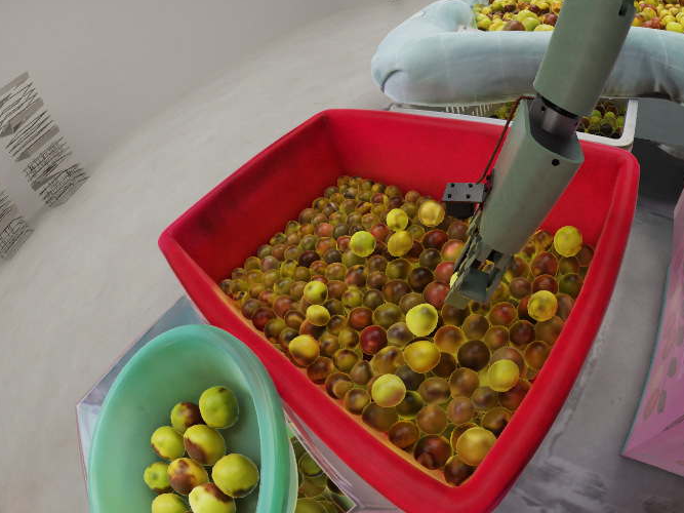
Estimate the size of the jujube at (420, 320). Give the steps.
Real span ≈ 3.5 cm
Opposite edges: (410, 331), (434, 307)
Apparent span = √((434 - 410)² + (331 - 307)²) = 34 px
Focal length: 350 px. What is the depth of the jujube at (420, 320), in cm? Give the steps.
Distance from the camera = focal length · real span / apparent span = 350 · 3.5 / 34 = 36.0 cm
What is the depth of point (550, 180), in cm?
19.1
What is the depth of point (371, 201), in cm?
58.0
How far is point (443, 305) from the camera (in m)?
0.394
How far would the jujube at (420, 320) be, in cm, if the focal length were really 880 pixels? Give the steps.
Distance from the camera = focal length · real span / apparent span = 880 · 3.5 / 34 = 90.6 cm
